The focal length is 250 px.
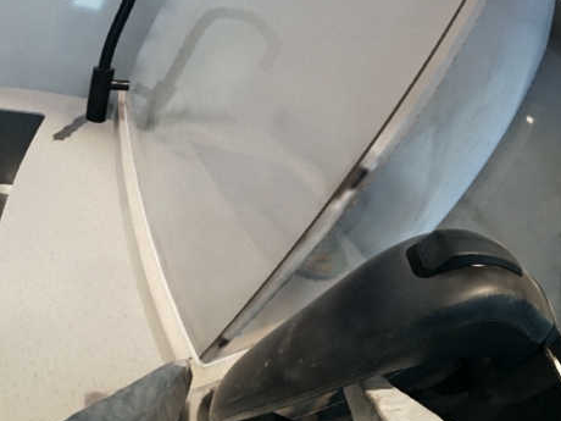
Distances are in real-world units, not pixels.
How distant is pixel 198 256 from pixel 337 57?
0.466 ft

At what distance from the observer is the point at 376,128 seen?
8.0cm

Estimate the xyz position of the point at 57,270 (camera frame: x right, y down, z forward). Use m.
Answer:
(-0.214, 0.058, 0.164)

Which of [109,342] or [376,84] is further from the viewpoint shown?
[109,342]

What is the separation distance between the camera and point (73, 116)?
0.359m

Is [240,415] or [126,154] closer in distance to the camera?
[240,415]

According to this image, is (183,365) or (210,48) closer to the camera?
(183,365)

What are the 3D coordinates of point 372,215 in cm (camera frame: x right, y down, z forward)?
(4.4, 0.2, 11.2)

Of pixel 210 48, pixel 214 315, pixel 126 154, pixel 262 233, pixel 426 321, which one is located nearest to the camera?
pixel 426 321

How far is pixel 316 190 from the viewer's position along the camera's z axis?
9.7 cm

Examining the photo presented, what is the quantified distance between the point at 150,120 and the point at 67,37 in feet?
1.417

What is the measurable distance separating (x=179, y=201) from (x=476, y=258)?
185mm

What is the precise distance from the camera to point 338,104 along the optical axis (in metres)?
0.091

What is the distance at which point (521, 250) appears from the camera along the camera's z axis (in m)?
0.277

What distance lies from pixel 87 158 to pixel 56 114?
7.37 inches

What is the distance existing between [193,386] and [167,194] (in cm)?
15.7

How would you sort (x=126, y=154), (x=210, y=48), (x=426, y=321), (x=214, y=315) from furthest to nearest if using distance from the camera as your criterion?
(x=126, y=154) → (x=210, y=48) → (x=214, y=315) → (x=426, y=321)

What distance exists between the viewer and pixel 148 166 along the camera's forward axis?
0.814 feet

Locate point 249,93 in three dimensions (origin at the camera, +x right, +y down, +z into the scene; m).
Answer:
(-0.018, -0.067, 0.130)

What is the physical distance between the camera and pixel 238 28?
146 millimetres

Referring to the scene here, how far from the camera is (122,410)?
0.120 ft

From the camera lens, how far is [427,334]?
0.120 feet
